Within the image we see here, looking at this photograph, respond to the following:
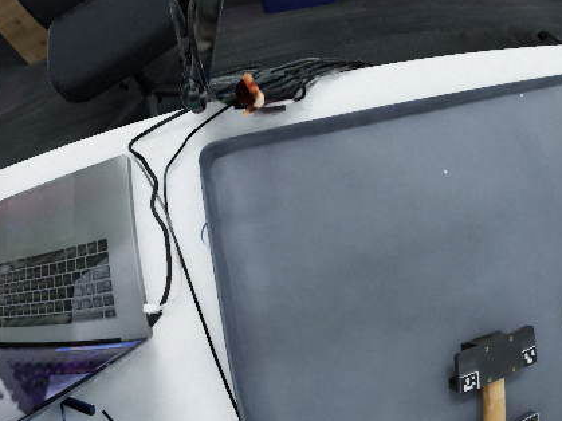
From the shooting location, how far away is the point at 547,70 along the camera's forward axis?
1.299 ft

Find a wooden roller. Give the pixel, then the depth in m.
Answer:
(486, 354), 0.261 m

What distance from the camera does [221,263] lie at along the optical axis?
0.349 metres

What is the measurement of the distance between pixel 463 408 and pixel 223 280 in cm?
32.1

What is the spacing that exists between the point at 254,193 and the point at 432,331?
26.5 cm

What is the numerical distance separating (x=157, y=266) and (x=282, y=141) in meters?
0.221

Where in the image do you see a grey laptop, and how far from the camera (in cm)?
(58, 321), 34.1 cm

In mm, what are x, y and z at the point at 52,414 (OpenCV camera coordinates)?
(-319, 312, 313)

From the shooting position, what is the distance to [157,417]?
0.313 metres

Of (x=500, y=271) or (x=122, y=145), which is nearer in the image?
(x=500, y=271)

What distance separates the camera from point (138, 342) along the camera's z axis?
31.0cm

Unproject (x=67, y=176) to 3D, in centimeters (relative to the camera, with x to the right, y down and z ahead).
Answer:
(-32.1, -4.2, 40.4)

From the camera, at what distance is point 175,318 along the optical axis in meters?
0.348

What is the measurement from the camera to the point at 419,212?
1.162 feet

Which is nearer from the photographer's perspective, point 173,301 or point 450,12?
point 173,301

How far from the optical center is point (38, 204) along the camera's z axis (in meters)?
0.395

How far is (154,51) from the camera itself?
0.850 metres

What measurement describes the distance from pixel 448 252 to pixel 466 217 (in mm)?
50
